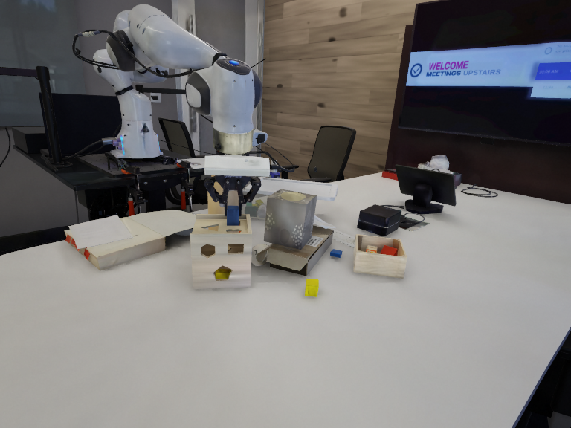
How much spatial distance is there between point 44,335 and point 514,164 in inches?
86.22

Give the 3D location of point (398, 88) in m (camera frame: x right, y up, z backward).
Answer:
(0.765, 0.851, -2.279)

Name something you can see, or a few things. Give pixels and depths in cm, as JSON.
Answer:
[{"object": "black tablet", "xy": [423, 193], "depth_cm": 145.5}, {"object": "wooden toy box", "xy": [210, 248], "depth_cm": 90.4}, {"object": "brown cardboard box", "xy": [305, 259], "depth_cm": 86.0}, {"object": "cream book", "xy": [141, 244], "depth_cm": 91.9}, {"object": "grey box", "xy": [287, 218], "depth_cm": 89.6}, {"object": "white paper", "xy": [111, 233], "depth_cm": 97.0}]

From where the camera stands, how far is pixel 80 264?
88.2cm

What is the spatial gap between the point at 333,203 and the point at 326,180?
30.43 inches

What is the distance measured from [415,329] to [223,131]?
57.1 cm

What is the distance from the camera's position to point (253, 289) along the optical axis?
2.646ft

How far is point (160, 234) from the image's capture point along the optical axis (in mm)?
983

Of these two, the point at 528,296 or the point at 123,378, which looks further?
the point at 528,296

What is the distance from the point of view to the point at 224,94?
0.655m

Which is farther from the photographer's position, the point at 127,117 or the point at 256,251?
the point at 127,117

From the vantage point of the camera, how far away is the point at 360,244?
1015 mm

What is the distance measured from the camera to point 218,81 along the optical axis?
2.138 ft

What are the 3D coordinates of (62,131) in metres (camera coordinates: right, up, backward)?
(-0.946, 0.352, -1.424)

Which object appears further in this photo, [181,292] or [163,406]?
[181,292]

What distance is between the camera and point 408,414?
0.500 metres

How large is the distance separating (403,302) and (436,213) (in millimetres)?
801

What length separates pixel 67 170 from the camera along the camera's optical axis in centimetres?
123.7
